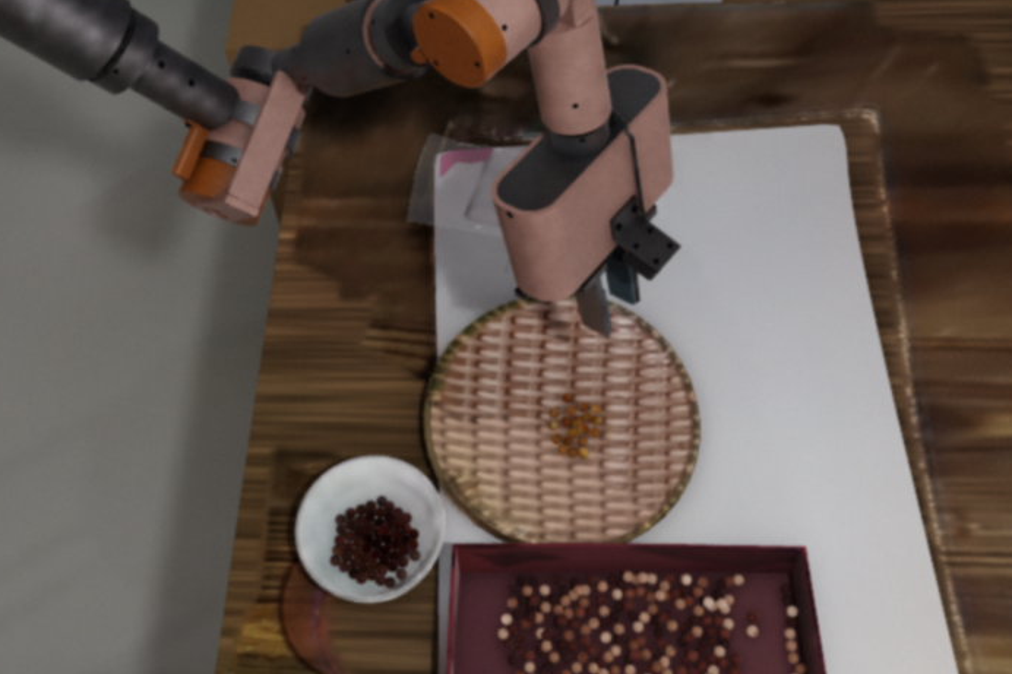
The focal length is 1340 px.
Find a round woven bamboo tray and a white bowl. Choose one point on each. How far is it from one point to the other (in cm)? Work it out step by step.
Round woven bamboo tray: pixel (509, 487), depth ≈ 102.9 cm
White bowl: pixel (328, 493), depth ≈ 102.3 cm
Gap in the image plane ≈ 13.9 cm
Depth gap = 102.9 − 102.3 = 0.6 cm
Total distance = √(gap in the image plane² + depth gap²) = √(13.9² + 0.6²) = 13.9 cm
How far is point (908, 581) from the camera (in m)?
0.967
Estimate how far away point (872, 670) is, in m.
0.933
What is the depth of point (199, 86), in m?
0.952
